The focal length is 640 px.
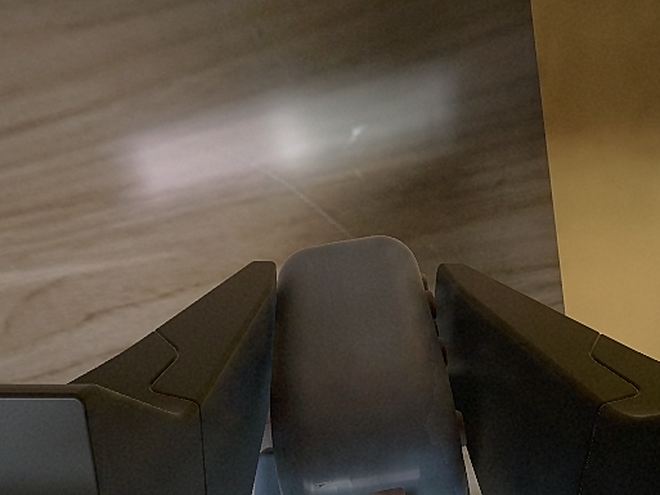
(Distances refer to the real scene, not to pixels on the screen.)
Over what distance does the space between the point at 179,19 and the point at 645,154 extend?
0.129 metres

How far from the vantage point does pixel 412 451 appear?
0.267 ft

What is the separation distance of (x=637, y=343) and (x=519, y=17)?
0.330 ft

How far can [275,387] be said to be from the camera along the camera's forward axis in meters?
0.089

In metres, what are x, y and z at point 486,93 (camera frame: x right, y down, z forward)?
(0.041, -0.041, 0.169)

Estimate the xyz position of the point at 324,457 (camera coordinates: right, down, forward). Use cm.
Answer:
(-0.1, 2.7, 8.2)

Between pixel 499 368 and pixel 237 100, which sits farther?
pixel 237 100

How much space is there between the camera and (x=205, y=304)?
0.280ft

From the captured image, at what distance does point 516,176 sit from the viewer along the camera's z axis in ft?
0.582

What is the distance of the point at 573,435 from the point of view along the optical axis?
0.214 feet

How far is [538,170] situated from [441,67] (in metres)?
0.039

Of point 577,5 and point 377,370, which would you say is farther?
point 577,5

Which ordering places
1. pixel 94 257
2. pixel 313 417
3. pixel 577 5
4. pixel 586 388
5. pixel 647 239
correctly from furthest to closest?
1. pixel 94 257
2. pixel 647 239
3. pixel 577 5
4. pixel 313 417
5. pixel 586 388

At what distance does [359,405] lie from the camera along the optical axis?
0.083 metres

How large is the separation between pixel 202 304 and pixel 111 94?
0.397 ft

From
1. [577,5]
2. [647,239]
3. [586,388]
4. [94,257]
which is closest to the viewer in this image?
[586,388]

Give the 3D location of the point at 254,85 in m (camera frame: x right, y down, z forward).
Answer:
(-0.021, -0.045, 0.177)

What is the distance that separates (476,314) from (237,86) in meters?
0.114

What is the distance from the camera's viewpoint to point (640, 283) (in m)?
0.183

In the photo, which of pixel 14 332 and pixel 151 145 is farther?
pixel 14 332

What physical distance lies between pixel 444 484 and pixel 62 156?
159mm

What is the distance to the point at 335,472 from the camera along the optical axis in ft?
0.269

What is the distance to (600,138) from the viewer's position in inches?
6.62
